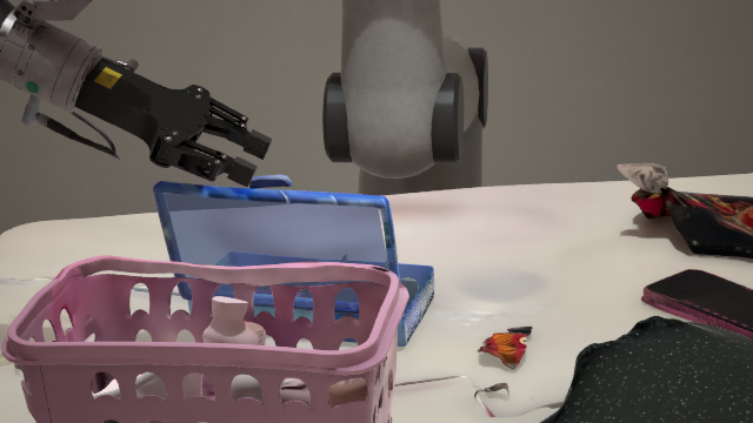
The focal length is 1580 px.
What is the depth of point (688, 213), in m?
1.526
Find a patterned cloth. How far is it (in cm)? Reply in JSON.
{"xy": [711, 230], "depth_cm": 150.8}
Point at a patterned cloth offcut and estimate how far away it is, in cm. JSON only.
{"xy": [506, 348], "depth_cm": 129.5}
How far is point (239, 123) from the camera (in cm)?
128.0
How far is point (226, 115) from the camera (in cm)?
127.6
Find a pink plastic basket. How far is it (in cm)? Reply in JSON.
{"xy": [65, 387], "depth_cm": 103.3}
